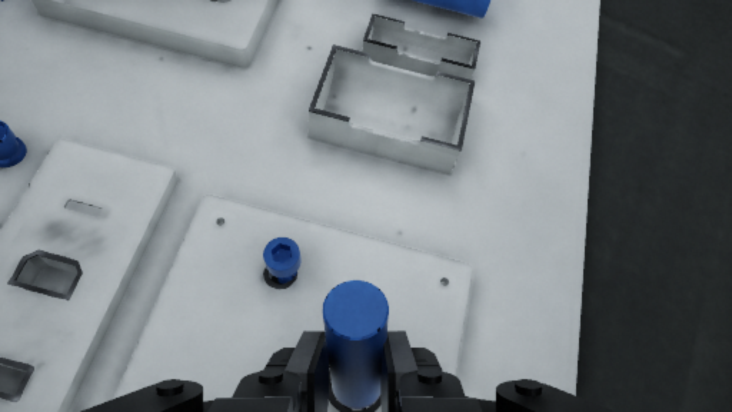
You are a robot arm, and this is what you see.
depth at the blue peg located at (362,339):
13 centimeters
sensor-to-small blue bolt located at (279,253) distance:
19 centimeters
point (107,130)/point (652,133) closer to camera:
point (107,130)
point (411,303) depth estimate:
21 centimeters
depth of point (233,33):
25 centimeters
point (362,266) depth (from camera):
21 centimeters
